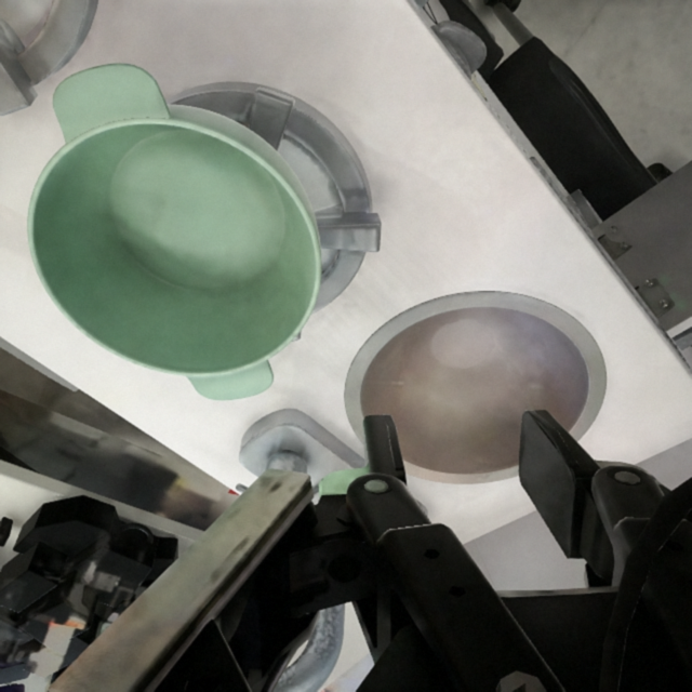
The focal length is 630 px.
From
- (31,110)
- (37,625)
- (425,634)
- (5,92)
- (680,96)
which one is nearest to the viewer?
(425,634)

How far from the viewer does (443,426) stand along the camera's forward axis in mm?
467

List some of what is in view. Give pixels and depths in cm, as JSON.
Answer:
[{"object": "light green pan", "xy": [175, 190], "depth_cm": 28.7}]

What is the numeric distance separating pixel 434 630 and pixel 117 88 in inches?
8.14

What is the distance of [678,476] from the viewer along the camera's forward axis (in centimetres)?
41.1

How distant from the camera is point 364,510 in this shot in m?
0.115

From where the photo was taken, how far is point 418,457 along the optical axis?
0.450 metres

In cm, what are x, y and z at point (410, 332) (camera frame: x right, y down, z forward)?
(4.4, -0.9, 43.4)

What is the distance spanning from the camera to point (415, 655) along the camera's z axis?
0.282ft

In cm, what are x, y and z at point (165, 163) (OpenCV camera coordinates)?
(-8.0, -8.1, 27.9)

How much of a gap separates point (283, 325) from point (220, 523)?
19.0 cm

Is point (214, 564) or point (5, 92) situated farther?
point (5, 92)

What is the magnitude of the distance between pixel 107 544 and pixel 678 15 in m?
1.213

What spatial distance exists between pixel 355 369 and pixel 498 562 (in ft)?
0.644

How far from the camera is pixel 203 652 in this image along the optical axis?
8.3 cm

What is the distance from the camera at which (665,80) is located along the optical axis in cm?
111.7

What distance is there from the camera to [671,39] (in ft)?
3.535

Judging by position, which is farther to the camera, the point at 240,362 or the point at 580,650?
the point at 240,362
